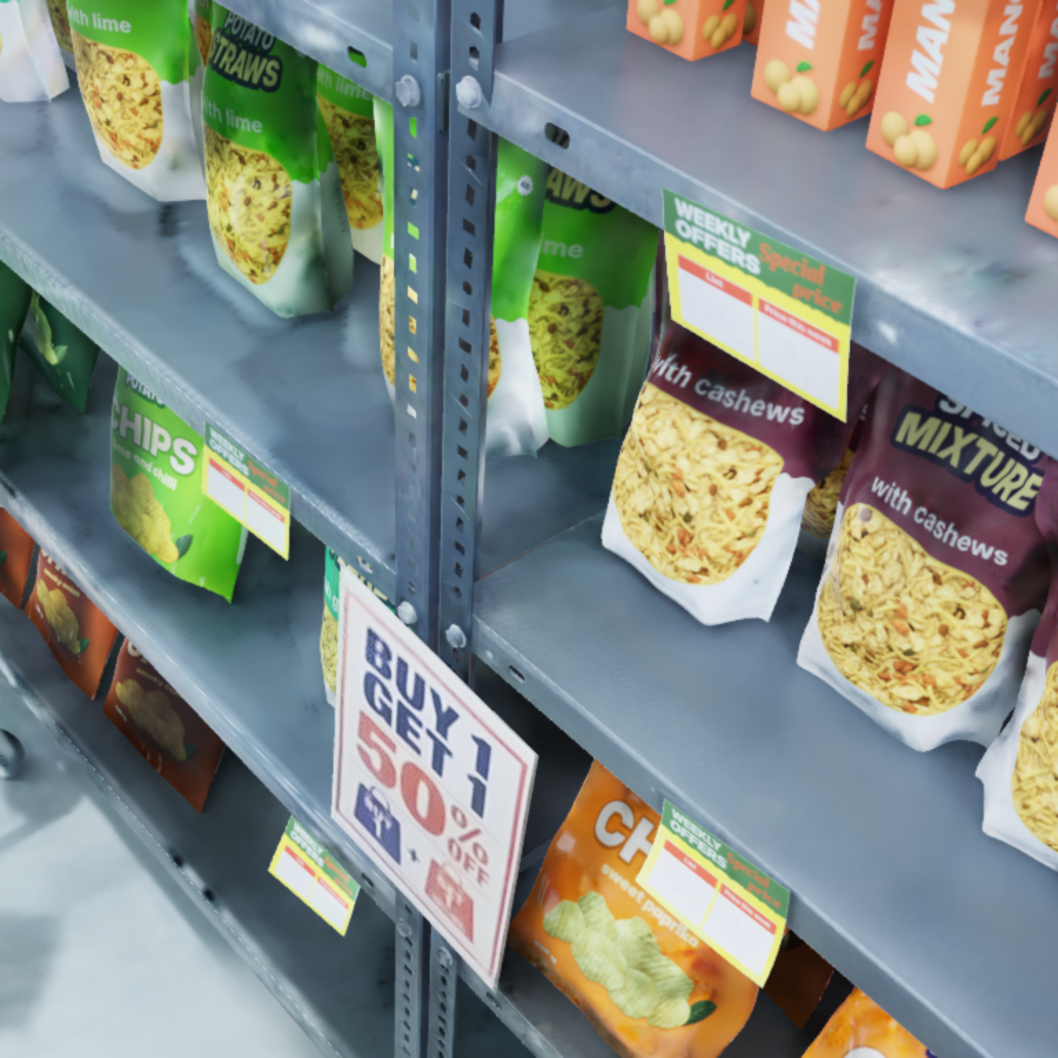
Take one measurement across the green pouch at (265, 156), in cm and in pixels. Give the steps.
Actual span ~ 10.9 cm
Edge pixels: (205, 165), (333, 147)
Span in pixels = sqrt((333 - 205)**2 + (165 - 147)**2) = 129 px
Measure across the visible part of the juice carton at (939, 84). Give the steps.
Actual span ~ 6.0 cm
Edge pixels: (880, 72), (1013, 99)
Span in pixels = sqrt((1013 - 880)**2 + (99 - 72)**2) = 136 px
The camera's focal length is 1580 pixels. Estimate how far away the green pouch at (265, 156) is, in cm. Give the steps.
Distance = focal length * actual span / span in pixels = 1580 * 10.9 / 129 = 133.5 cm
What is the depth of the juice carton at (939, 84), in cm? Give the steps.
Distance = focal length * actual span / span in pixels = 1580 * 6.0 / 136 = 69.7 cm
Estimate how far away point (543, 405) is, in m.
1.194
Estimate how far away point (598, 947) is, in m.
1.193
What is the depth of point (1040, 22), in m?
0.695
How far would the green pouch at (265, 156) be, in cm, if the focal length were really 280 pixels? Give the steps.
Distance = focal length * actual span / span in pixels = 280 * 10.9 / 129 = 23.7 cm
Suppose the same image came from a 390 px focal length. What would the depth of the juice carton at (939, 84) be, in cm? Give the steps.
Distance = focal length * actual span / span in pixels = 390 * 6.0 / 136 = 17.2 cm
